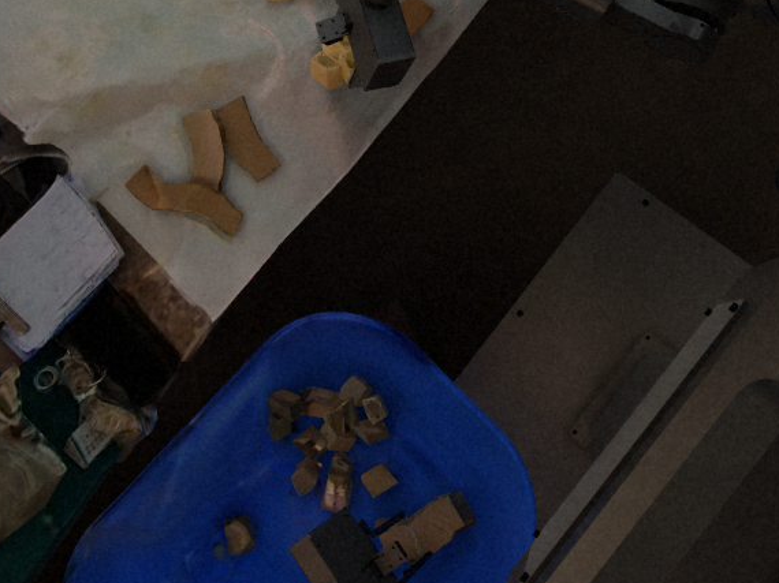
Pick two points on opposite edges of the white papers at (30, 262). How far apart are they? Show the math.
Actual size ~ 14.7 cm
Endpoints: (2, 236), (80, 308)
Size in the image = sqrt((80 - 2)**2 + (308 - 236)**2) = 106 px
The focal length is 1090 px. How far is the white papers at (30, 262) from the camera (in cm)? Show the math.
Distance from the camera = focal length * actual size / size in the image = 1090 * 14.7 / 106 = 151.2 cm
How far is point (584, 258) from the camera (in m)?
1.603
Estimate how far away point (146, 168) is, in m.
1.458
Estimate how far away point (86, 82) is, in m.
1.454
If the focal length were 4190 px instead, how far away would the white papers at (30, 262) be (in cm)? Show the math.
Distance from the camera = focal length * actual size / size in the image = 4190 * 14.7 / 106 = 581.1 cm
